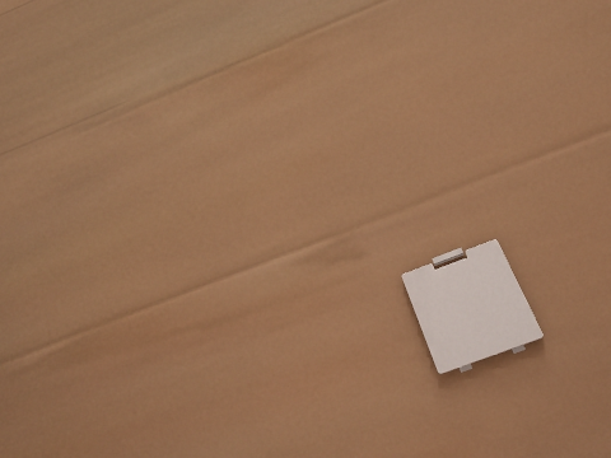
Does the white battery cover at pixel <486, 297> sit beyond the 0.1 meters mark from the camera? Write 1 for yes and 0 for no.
1
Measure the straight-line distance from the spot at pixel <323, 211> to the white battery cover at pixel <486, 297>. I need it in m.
approx 0.115 meters
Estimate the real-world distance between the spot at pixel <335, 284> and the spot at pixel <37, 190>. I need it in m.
Looks like 0.260 meters.
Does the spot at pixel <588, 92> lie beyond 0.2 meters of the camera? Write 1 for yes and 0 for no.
1
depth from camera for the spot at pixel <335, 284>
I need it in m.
The camera is 0.319 meters from the spot at pixel <335, 284>.
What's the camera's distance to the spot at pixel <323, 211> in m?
Maybe 0.341 meters.
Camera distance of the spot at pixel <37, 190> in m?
Around 0.427 meters.
